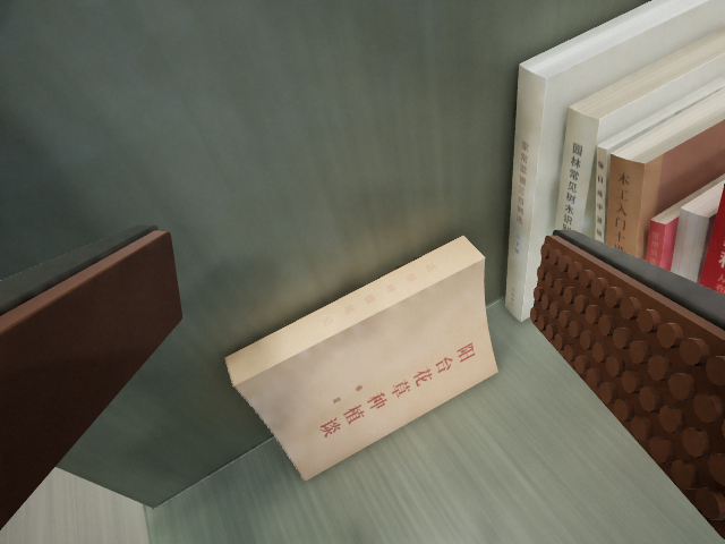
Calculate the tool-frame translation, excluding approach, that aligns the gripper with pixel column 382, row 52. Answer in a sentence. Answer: Slide 1.5 centimeters right and 6.6 centimeters up.
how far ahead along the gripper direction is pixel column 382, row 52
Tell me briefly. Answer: Close to 15.5 centimeters.
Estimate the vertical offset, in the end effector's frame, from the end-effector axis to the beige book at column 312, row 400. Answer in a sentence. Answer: Go 18.3 centimeters down.
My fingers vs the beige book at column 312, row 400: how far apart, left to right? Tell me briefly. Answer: Estimate: 3.6 centimeters left.
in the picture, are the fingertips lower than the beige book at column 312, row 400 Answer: No.
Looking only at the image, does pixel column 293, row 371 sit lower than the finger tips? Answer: Yes.
